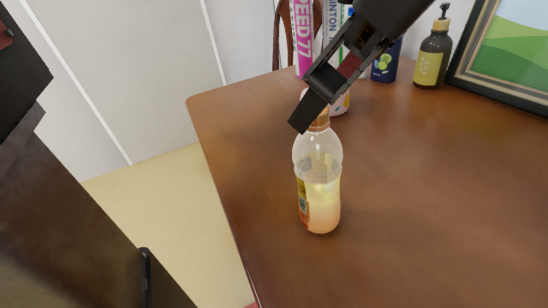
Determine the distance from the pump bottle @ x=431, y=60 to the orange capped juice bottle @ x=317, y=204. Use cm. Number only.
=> 56.2
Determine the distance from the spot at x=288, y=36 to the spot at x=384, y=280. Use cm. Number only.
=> 124.1
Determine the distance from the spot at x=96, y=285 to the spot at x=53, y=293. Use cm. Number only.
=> 4.6
